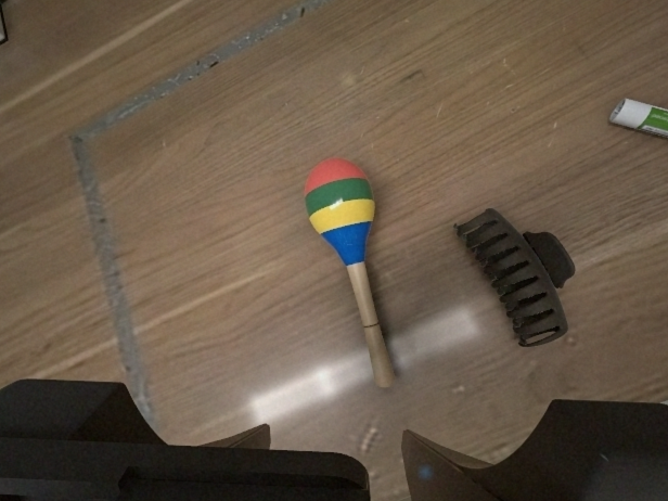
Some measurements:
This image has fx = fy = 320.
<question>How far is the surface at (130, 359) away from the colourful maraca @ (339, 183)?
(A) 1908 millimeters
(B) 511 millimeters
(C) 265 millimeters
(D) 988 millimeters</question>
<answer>C</answer>
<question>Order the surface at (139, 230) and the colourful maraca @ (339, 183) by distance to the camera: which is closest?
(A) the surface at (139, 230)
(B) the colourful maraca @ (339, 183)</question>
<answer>B</answer>
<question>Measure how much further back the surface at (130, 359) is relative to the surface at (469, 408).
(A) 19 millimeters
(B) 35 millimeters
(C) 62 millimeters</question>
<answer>C</answer>
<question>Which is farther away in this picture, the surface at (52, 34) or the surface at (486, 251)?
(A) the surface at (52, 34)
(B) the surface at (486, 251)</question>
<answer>A</answer>
